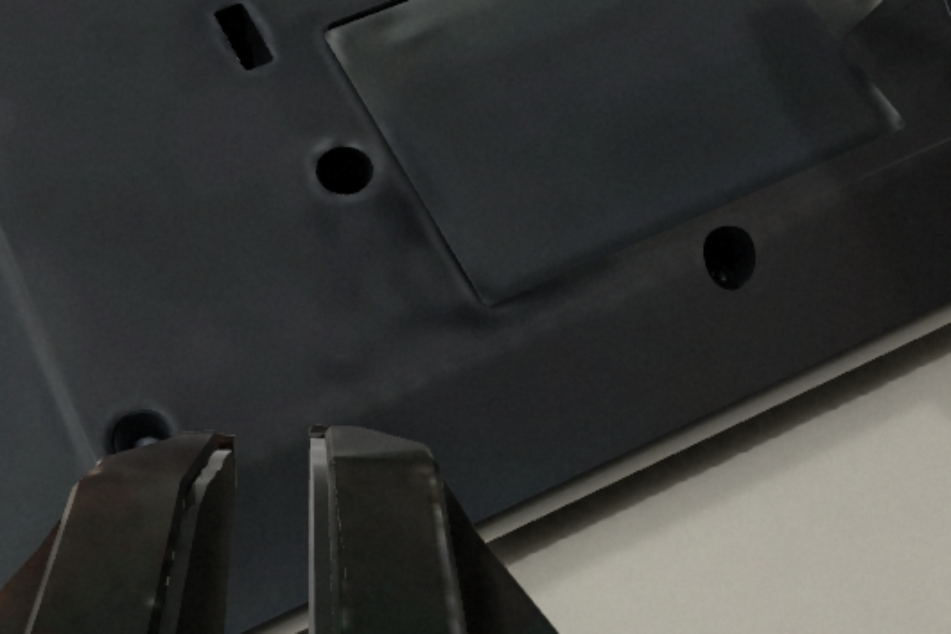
**Question:** In the wrist view, how should the gripper be shifted to sit in line with the grey battery cover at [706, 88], in centimetres?
**Answer:** right 5.2, then up 2.0

**Question:** hmm, the surface at [406, 130]... left of my hand or right?
**Answer:** right

**Question:** What is the projected distance from the fingertips to the grey battery cover along the approach direction, in centimetres? Just the number.
**Answer:** 5.9

